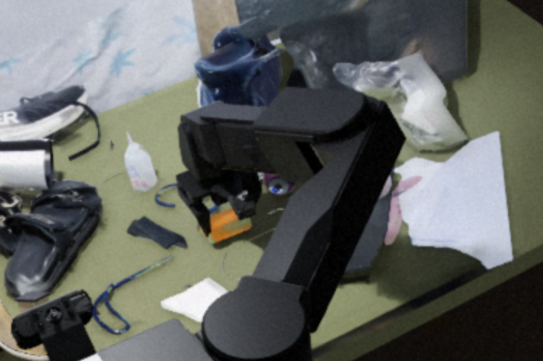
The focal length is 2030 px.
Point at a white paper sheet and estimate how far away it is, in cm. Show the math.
Location: (430, 210)
Opposite edges: (401, 210), (506, 198)
Span in the image = √((506 - 401)² + (210 - 198)²) = 106 px
Physical span ≈ 14.5 cm
Distance = focal length · physical span / span in the image = 2030 · 14.5 / 106 = 277.7 cm
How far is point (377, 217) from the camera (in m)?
2.849
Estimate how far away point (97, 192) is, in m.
2.992
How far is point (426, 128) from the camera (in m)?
2.949
